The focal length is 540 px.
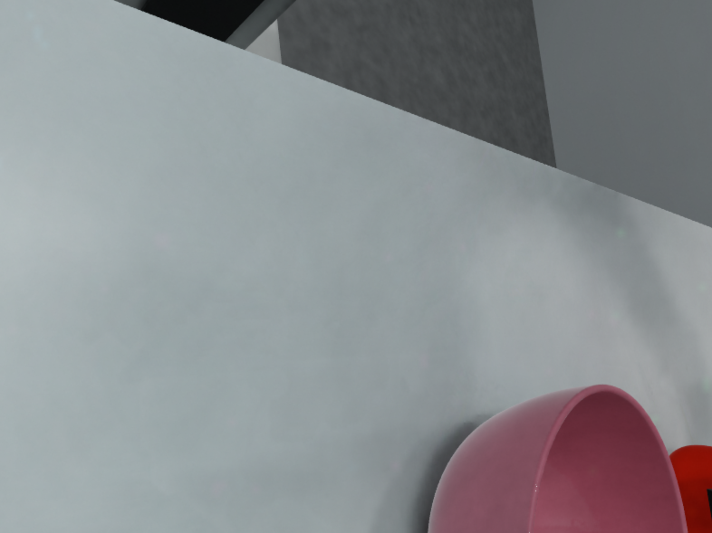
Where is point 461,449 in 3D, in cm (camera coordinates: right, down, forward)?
(4.7, 8.1, 23.6)

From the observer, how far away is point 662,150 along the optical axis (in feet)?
6.036

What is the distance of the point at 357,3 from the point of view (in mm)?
1497

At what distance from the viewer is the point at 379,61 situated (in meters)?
1.510

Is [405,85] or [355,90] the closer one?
[355,90]

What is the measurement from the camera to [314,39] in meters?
1.358

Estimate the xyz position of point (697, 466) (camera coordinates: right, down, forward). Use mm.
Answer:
(249, 146, 394)

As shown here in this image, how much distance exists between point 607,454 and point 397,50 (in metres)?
1.479

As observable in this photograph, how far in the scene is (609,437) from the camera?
0.274 meters

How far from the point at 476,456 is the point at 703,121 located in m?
1.936

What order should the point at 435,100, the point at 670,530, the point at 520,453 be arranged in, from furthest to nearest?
the point at 435,100 → the point at 670,530 → the point at 520,453

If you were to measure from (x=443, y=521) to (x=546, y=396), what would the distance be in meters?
0.068

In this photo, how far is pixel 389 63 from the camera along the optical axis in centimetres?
153.8

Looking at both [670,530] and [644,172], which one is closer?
[670,530]

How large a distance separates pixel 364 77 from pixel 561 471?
1318 millimetres

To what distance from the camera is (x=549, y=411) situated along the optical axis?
212mm

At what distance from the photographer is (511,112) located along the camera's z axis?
1.956 m

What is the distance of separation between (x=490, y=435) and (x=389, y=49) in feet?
4.903

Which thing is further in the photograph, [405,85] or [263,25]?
[405,85]

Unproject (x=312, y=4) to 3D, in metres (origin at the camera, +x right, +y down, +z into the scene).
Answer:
(-0.108, -0.651, 1.379)

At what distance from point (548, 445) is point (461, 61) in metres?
1.781

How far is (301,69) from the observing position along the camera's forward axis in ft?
4.285

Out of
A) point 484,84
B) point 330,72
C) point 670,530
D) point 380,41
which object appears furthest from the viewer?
point 484,84
